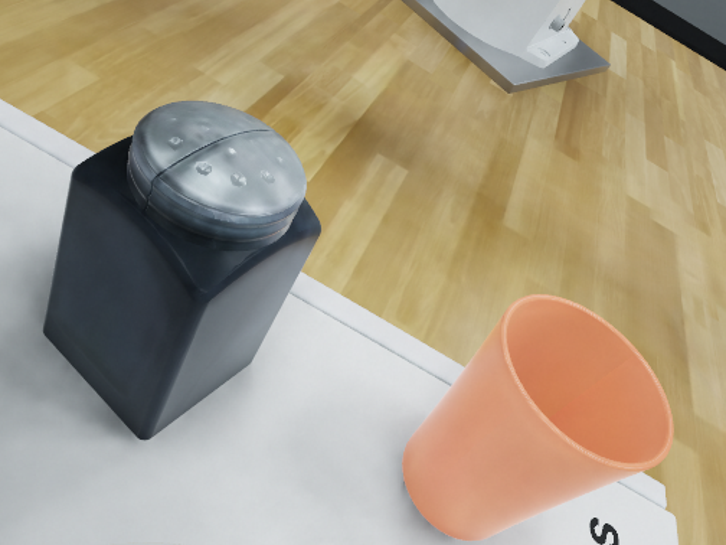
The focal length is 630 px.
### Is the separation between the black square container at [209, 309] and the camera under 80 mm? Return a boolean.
false

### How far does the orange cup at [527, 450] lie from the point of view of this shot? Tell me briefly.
Looks like 120 mm.

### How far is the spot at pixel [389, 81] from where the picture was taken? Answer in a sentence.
It's about 557 mm away.

